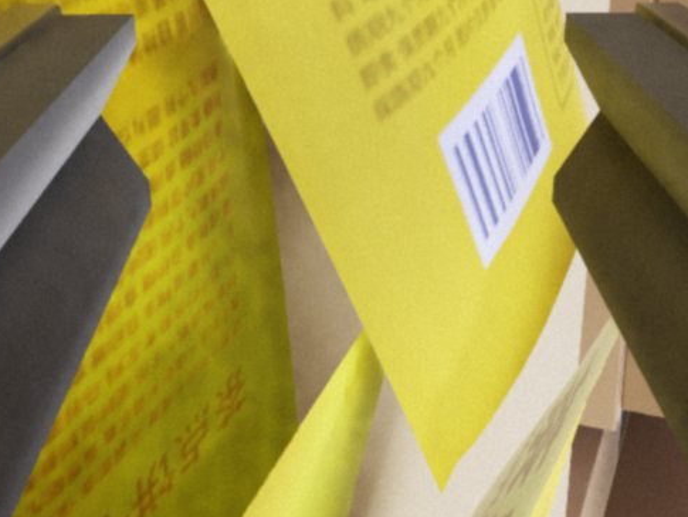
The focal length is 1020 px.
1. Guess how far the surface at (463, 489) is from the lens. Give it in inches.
17.7 in or so.
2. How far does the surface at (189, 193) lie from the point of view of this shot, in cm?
About 15.9 cm from the camera.
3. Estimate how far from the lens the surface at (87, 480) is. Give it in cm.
14.9 cm, roughly.
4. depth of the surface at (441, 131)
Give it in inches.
The camera is 6.0 in from the surface at (441, 131).
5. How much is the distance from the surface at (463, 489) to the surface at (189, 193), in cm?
Estimated: 32.1 cm.
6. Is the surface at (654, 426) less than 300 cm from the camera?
yes
